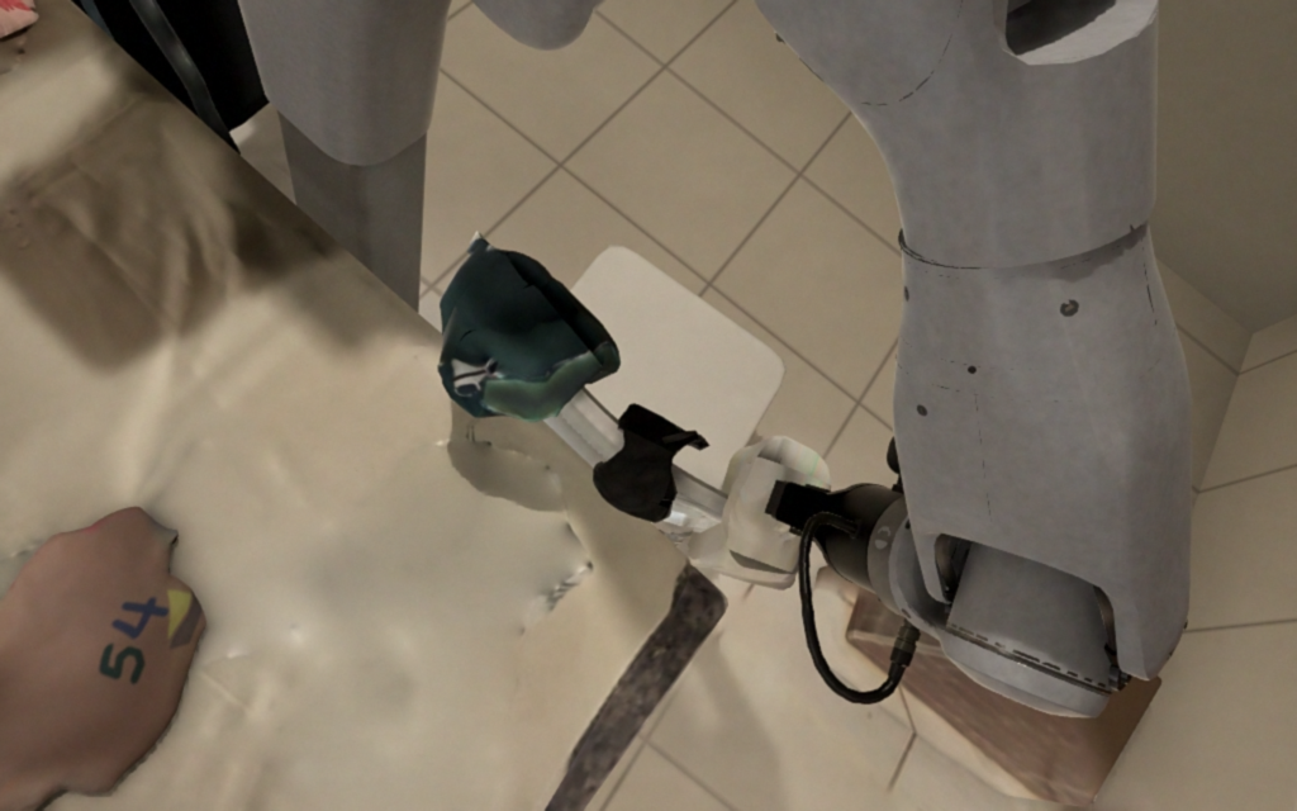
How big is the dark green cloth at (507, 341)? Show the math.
True span ≈ 15.4 cm
Endpoints: (449, 283), (568, 402)
Span in the image = √((568 - 449)² + (402 - 283)²) = 168 px
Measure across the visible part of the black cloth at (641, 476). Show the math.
True span ≈ 9.0 cm
Endpoints: (624, 511), (669, 420)
Span in the image = √((669 - 624)² + (511 - 420)²) = 102 px
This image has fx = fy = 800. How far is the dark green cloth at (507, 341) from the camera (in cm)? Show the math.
Distance = focal length · true span / span in the image = 800 · 15.4 / 168 = 73.3 cm
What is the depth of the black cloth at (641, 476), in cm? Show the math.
Distance = focal length · true span / span in the image = 800 · 9.0 / 102 = 70.6 cm
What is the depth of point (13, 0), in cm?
83.4
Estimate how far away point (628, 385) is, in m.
1.272
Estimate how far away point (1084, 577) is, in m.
0.318
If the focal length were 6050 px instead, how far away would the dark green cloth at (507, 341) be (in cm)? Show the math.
Distance = focal length · true span / span in the image = 6050 · 15.4 / 168 = 554.6 cm
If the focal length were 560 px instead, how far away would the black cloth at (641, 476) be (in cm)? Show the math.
Distance = focal length · true span / span in the image = 560 · 9.0 / 102 = 49.4 cm
